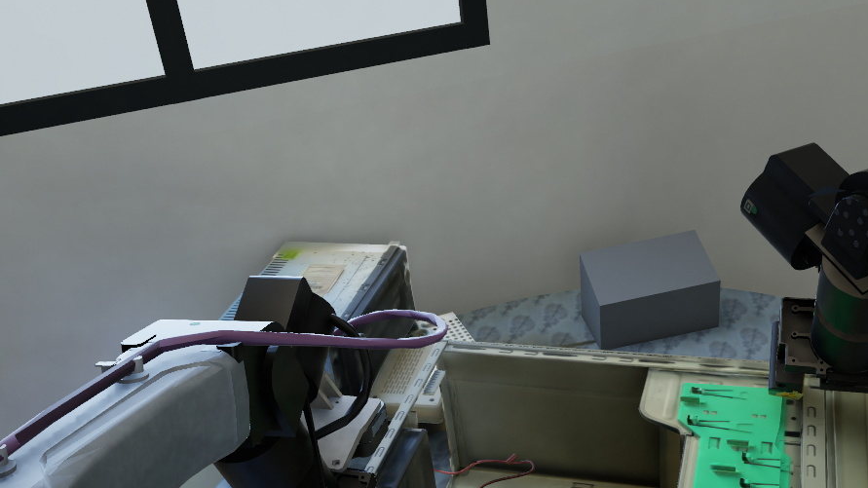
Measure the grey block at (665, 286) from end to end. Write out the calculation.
Physical size: about 17.1 cm
Opposite edges: (581, 304), (717, 276)
Apparent size = sqrt((717 - 581)^2 + (304 - 276)^2) = 139 px
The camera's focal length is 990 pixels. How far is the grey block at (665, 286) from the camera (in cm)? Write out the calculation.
Distance = focal length * physical size / apparent size = 990 * 17.1 / 139 = 121.8 cm
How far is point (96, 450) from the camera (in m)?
0.391
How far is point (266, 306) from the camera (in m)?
0.616
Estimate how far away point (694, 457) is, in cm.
77.8
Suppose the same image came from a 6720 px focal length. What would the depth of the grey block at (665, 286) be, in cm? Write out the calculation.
Distance = focal length * physical size / apparent size = 6720 * 17.1 / 139 = 826.7 cm
